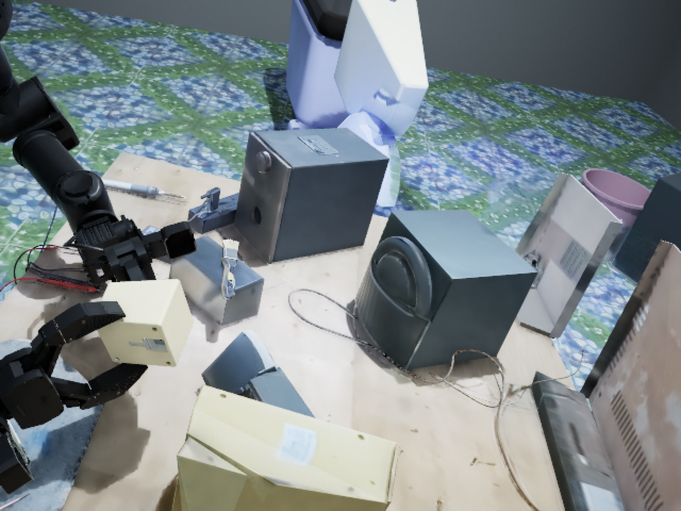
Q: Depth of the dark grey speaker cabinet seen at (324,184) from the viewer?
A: 1.37 m
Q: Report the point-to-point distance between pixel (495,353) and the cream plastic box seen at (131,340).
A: 0.73 m
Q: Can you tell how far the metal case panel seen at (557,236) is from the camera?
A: 1.51 m
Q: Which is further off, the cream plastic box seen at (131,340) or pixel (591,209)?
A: Pixel (591,209)
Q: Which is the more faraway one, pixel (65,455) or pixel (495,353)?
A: Pixel (495,353)
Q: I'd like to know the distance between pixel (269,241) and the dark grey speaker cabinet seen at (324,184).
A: 0.16 m
